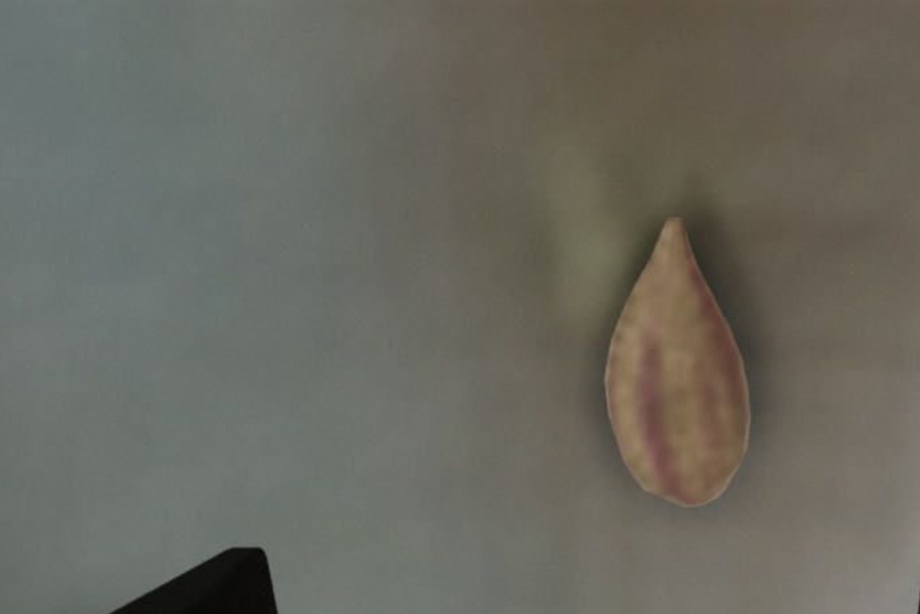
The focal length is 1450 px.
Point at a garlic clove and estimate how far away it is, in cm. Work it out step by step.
Position in the image: (689, 396)
Edge pixels: (604, 377), (739, 351)
Size in the image = sqrt((739 - 604)^2 + (377 - 351)^2) = 137 px
True size: about 1.5 cm
Depth = focal length * true size / size in the image = 1450 * 1.5 / 137 = 15.9 cm
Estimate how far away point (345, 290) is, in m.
0.169
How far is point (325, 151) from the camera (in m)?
0.159
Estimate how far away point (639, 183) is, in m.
0.160
